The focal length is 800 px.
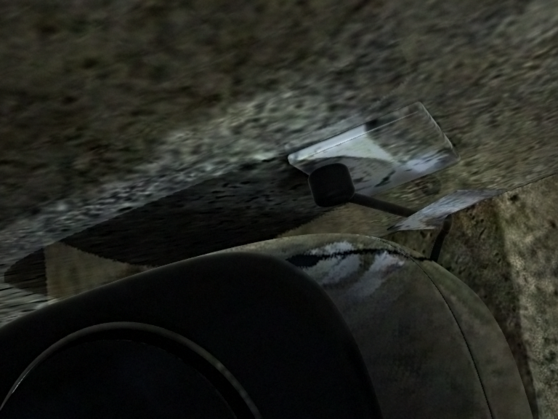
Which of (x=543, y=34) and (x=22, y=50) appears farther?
(x=543, y=34)

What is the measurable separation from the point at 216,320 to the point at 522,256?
0.344 metres

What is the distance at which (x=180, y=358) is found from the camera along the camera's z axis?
0.332m

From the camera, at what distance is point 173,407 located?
1.040 feet

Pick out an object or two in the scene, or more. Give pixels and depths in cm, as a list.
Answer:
- socket [389, 137]: 39.9 cm

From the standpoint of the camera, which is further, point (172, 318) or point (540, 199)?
point (540, 199)

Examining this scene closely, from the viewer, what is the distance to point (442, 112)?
0.404 m

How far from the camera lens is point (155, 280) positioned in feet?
1.141

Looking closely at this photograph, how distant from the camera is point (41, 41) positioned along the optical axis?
242 mm

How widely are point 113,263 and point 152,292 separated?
15.9 cm

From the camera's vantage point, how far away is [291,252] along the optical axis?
1.170ft

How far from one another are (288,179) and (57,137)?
0.518 feet

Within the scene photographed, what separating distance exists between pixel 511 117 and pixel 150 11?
10.29 inches

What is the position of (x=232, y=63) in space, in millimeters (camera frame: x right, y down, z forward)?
(-17, -53, 290)

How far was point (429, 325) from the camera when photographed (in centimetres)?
40.0

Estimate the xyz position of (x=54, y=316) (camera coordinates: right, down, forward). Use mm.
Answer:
(-102, 48, 364)

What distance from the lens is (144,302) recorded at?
34.5 centimetres

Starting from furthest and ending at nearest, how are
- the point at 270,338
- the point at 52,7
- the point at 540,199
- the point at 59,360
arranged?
1. the point at 540,199
2. the point at 59,360
3. the point at 270,338
4. the point at 52,7
